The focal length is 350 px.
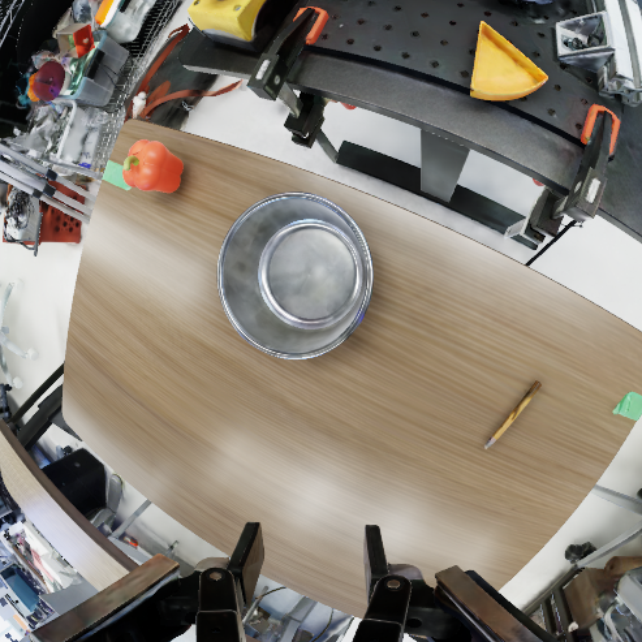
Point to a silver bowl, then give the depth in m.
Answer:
(283, 250), 0.293 m

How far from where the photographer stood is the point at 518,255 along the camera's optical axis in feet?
2.767

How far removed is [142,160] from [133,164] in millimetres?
12

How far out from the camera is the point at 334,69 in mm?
251

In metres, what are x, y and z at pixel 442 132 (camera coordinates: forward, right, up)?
(0.240, 0.096, 0.150)

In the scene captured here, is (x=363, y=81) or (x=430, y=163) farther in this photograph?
(x=430, y=163)

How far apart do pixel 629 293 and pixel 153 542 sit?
92.12 inches

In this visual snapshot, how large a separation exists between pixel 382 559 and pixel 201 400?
0.275m

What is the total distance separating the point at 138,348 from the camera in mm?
360

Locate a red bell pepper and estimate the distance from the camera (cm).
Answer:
(145,173), 26.1 cm

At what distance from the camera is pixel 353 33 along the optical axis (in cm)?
23.0

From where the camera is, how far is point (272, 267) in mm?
298

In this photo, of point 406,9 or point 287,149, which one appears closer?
point 406,9

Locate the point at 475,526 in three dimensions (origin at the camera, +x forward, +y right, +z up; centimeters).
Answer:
(28.1, 14.7, -20.5)

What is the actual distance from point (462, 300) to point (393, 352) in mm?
69

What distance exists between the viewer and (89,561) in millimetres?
284

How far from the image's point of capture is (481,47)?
19.9 centimetres

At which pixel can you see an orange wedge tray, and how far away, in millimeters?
(503, 72), 198 millimeters

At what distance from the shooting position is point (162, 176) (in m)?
0.274
